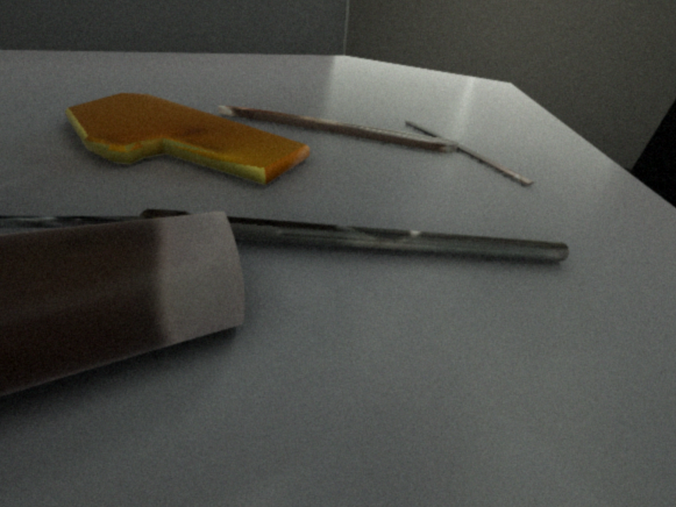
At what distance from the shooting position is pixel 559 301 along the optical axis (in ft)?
0.268

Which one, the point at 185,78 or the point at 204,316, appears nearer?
the point at 204,316

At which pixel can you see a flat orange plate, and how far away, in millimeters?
(263, 157), 128 millimeters

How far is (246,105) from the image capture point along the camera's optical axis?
0.779ft

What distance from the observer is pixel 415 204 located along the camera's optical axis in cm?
12.3

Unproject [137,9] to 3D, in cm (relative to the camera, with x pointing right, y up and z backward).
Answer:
(-28.4, 35.5, -42.4)

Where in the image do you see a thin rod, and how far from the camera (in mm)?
(424, 142), 182 mm

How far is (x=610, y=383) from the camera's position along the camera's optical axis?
6.3cm

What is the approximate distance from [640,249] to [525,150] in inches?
5.24

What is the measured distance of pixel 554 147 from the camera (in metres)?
0.229

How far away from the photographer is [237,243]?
0.307 ft

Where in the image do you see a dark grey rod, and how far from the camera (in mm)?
(405, 242), 91 mm

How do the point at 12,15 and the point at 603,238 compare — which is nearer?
the point at 603,238

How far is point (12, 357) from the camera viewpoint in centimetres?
4.6

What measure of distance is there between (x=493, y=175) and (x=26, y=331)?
0.185m

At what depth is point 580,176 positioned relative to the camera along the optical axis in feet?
0.569

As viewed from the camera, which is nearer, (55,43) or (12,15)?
(12,15)

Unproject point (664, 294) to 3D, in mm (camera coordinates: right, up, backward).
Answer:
(106, -13, -87)

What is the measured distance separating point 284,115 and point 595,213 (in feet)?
0.621

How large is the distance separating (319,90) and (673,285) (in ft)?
1.142
